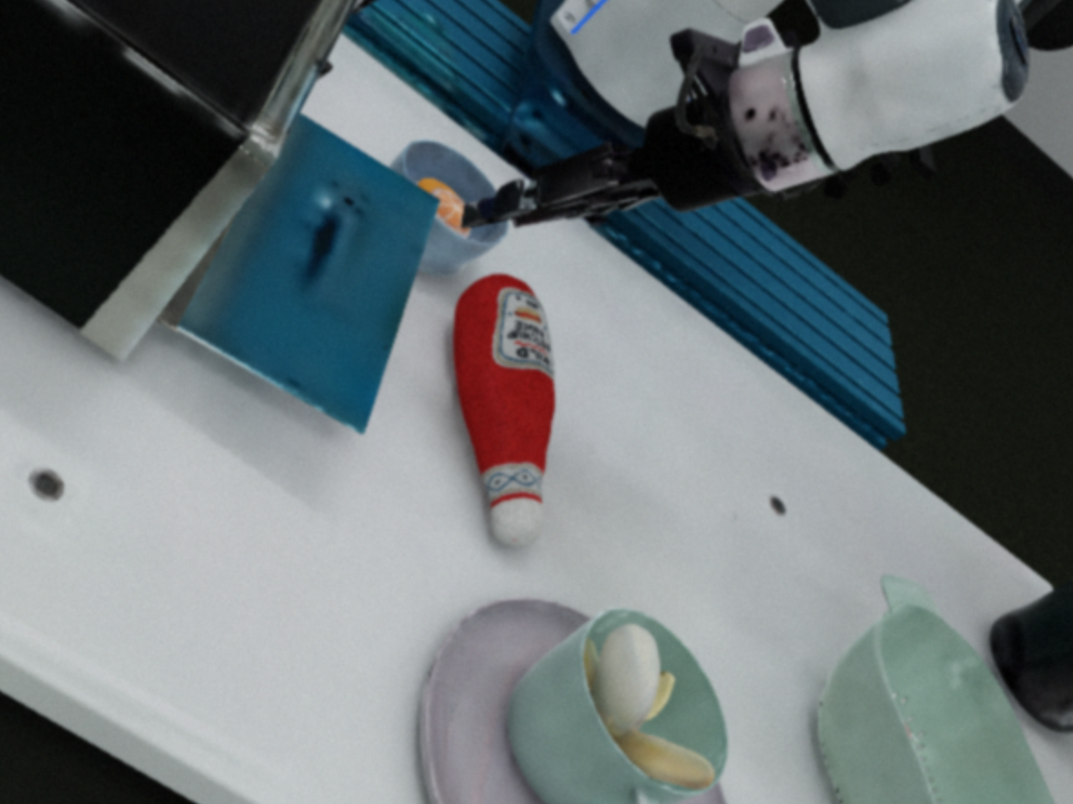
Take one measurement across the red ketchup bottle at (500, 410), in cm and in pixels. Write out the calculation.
Physical size ≈ 7.1 cm
Endpoints: (462, 416), (554, 402)
Size in the image = √((554 − 462)² + (416 − 402)²) = 93 px
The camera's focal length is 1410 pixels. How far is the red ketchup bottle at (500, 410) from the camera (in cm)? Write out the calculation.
Distance = focal length × physical size ÷ size in the image = 1410 × 7.1 ÷ 93 = 107.6 cm
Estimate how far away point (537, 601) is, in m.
1.001
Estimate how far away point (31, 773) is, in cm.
134.0
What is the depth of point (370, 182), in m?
1.109
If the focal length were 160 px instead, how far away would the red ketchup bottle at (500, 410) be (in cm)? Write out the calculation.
Distance = focal length × physical size ÷ size in the image = 160 × 7.1 ÷ 93 = 12.2 cm
